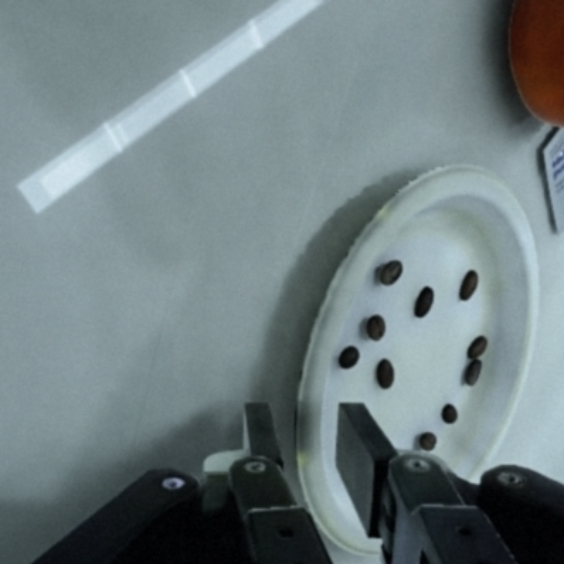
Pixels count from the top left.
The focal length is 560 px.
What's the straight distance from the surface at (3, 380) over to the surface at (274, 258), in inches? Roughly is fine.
Roughly 3 in.
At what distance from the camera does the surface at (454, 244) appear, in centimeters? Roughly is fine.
Roughly 24 cm.
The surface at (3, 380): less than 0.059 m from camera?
Nope.
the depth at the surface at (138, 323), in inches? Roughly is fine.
Roughly 6 in.
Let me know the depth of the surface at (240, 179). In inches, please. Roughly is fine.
Roughly 6 in.
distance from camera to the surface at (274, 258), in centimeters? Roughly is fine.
Roughly 18 cm.
